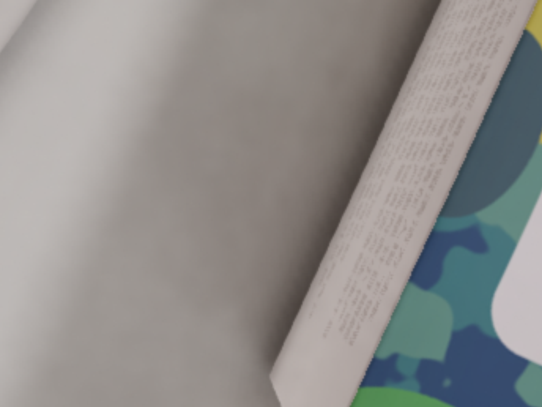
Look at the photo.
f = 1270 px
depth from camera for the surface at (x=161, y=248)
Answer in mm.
219 millimeters from the camera.
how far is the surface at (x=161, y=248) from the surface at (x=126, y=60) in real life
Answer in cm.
Somewhere around 3 centimeters.
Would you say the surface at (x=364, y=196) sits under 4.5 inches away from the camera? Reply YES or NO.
NO
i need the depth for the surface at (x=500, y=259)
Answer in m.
About 0.15 meters from the camera.
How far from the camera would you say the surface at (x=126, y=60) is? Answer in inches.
9 inches, roughly.
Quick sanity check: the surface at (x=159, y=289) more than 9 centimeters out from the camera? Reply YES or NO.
YES
